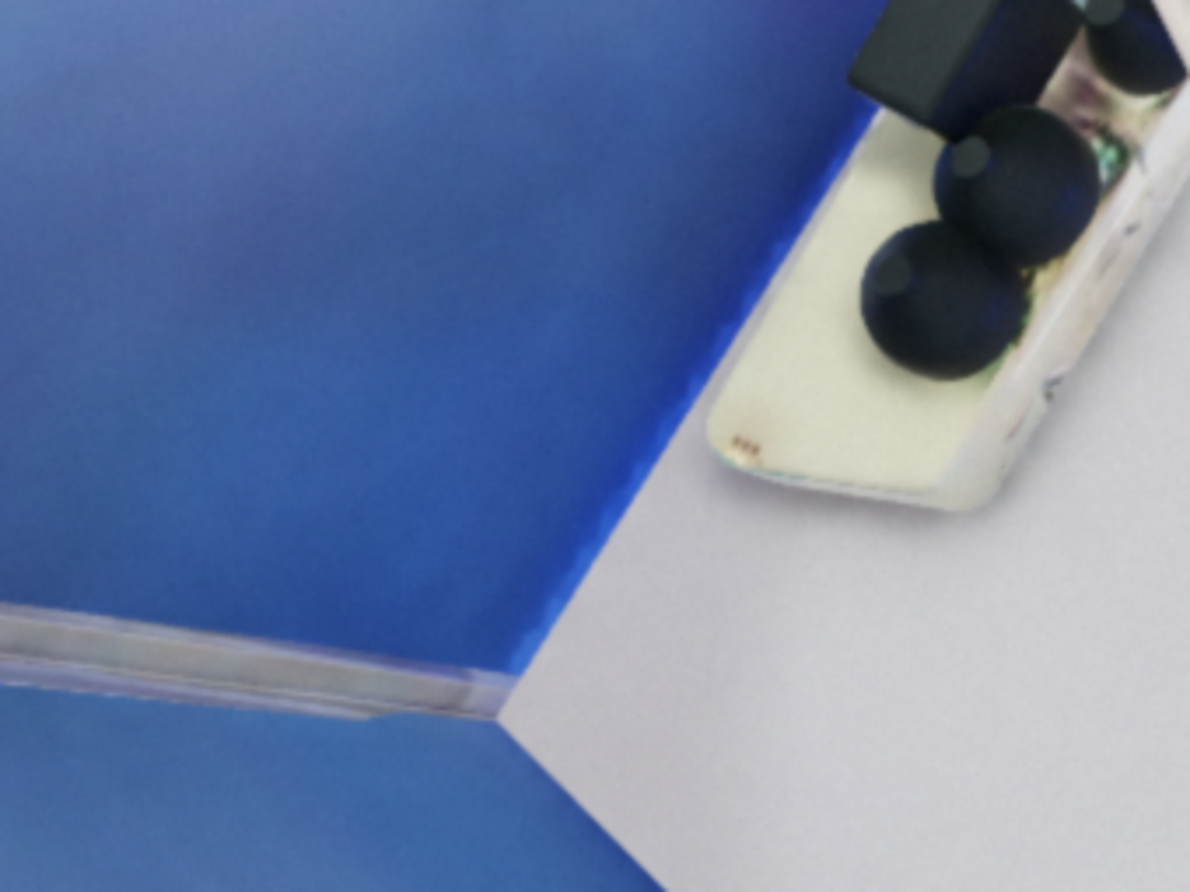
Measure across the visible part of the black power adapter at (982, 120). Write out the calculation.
True size ≈ 7.1 cm
Endpoints: (870, 31), (1095, 210)
Size in the image = √((1095 − 870)² + (210 − 31)²) = 288 px
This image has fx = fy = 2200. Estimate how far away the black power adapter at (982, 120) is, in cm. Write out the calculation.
Distance = focal length × true size ÷ size in the image = 2200 × 7.1 ÷ 288 = 54.2 cm
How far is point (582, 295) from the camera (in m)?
0.620
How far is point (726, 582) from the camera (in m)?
0.630
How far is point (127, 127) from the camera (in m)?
0.483
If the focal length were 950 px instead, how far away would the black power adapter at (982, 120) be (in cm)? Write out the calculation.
Distance = focal length × true size ÷ size in the image = 950 × 7.1 ÷ 288 = 23.4 cm
